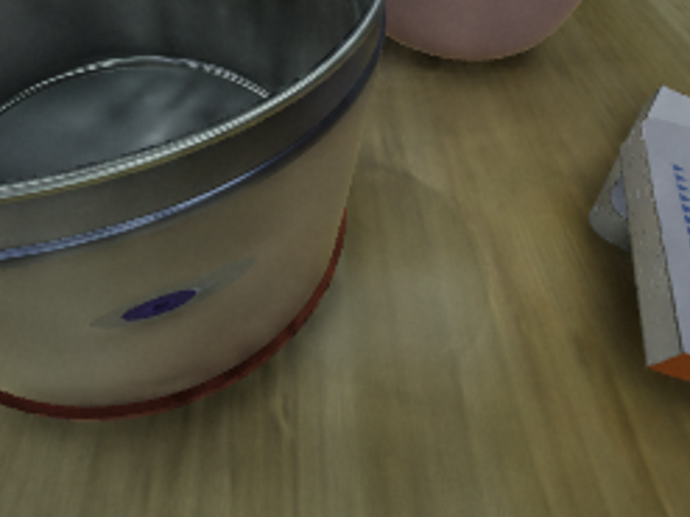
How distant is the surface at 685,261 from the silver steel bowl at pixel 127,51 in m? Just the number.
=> 0.176
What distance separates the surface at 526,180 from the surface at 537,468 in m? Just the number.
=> 0.099
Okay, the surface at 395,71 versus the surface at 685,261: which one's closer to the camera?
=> surface at 685,261
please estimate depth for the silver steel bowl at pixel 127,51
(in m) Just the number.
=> 0.130
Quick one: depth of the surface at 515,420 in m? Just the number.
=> 0.121
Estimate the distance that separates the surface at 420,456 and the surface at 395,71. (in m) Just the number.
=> 0.155
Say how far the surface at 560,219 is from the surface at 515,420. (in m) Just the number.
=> 0.076
